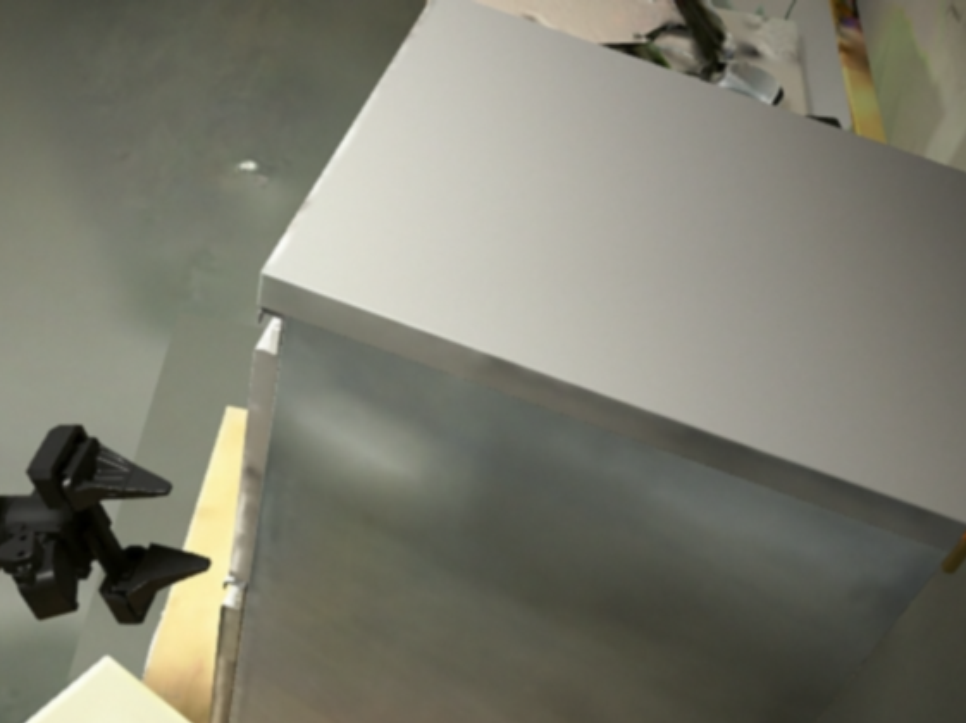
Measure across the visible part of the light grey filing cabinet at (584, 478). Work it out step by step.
Physical span ~ 46.4 cm
Opposite edges: (253, 363), (917, 594)
Span in the image = sqrt((917 - 253)**2 + (594 - 363)**2) = 703 px
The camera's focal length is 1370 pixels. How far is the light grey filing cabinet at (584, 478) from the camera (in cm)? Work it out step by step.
Distance from the camera = focal length * physical span / span in the image = 1370 * 46.4 / 703 = 90.4 cm
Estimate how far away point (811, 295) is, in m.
0.950
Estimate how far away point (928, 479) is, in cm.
85.8
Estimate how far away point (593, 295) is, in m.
0.904
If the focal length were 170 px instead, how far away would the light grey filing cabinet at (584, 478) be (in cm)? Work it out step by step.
Distance from the camera = focal length * physical span / span in the image = 170 * 46.4 / 703 = 11.2 cm
